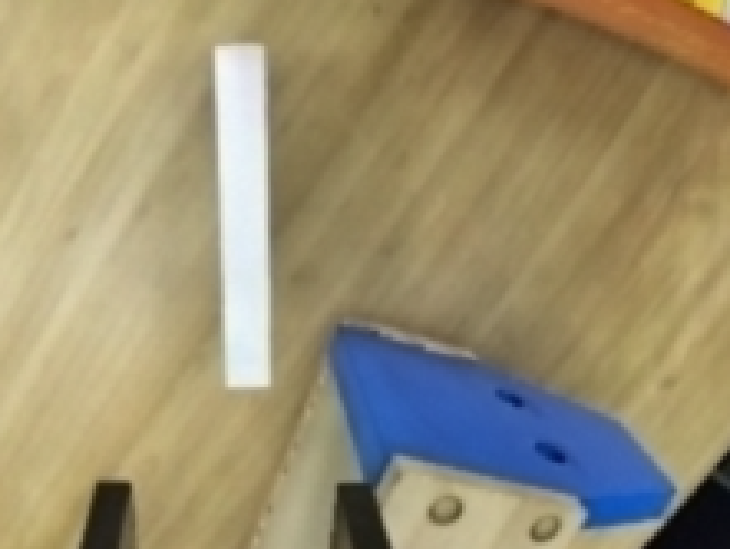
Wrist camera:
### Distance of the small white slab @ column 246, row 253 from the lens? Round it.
I'd say 20 centimetres.

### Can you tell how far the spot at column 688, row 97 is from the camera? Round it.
Roughly 30 centimetres.

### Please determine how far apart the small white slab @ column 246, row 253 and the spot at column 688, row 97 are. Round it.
My estimate is 23 centimetres.

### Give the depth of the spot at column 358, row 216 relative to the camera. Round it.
It's roughly 29 centimetres from the lens.

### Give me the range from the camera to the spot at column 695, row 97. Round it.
Roughly 30 centimetres.

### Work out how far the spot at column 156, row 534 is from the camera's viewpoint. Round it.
It's 33 centimetres away.

